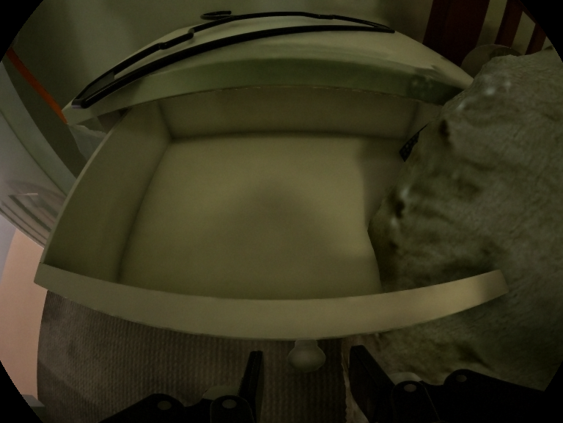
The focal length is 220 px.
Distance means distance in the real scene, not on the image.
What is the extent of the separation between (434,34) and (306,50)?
247 millimetres

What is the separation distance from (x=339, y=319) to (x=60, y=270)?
12.7 centimetres

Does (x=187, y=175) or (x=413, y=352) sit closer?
(x=413, y=352)

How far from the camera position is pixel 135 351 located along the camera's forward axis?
1.770 feet

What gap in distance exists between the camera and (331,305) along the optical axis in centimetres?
6.4

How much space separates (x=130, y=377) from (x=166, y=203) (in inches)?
30.84

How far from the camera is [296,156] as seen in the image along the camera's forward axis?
20.6cm

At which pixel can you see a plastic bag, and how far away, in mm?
(81, 134), 245 mm

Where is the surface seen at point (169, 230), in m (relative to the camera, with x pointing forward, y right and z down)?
(0.160, -0.090, 0.016)

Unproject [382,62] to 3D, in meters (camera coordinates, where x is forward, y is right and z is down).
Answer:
(0.110, 0.066, -0.097)

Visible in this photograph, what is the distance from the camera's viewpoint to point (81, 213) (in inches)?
3.99

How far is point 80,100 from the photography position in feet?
0.275

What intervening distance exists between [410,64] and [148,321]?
21.1 cm

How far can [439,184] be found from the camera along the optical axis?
0.101 meters

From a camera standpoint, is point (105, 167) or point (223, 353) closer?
point (105, 167)

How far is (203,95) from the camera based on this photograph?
187mm

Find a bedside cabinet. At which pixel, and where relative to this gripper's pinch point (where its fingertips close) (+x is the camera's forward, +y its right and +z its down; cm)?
[239, 248], offset (6.3, -4.3, -4.9)

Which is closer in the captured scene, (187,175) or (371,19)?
(187,175)

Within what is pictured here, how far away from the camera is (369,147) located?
0.215m

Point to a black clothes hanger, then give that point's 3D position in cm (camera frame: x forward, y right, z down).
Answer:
[99,84], at (9.8, -12.8, -8.9)
